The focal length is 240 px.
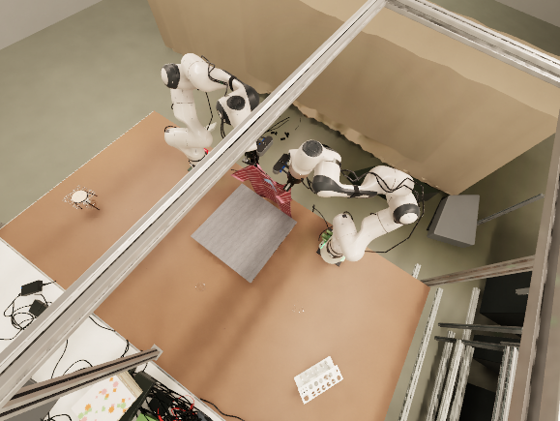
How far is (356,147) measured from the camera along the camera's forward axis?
2.766m

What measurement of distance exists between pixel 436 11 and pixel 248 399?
5.385 feet

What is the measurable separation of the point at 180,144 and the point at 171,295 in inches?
33.60

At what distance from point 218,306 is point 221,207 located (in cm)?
58.4

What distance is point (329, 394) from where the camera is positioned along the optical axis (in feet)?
4.043

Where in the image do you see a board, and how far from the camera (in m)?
(244, 226), 1.500 m

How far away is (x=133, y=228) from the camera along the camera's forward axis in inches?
10.86

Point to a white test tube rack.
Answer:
(316,372)

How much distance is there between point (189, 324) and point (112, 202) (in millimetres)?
924

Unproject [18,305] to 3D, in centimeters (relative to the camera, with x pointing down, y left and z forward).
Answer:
(49.6, 135.8, 137.7)

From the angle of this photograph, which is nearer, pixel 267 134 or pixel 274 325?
pixel 274 325

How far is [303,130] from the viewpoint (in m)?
2.837

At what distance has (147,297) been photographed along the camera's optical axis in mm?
1399

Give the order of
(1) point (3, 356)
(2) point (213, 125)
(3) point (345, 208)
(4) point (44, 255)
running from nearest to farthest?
(1) point (3, 356), (4) point (44, 255), (3) point (345, 208), (2) point (213, 125)

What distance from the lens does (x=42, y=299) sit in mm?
1390

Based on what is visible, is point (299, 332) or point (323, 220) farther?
point (323, 220)

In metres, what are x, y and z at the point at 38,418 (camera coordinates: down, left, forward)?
(0.937, 1.078, 1.182)

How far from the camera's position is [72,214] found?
5.178 feet

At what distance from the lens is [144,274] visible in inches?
57.00
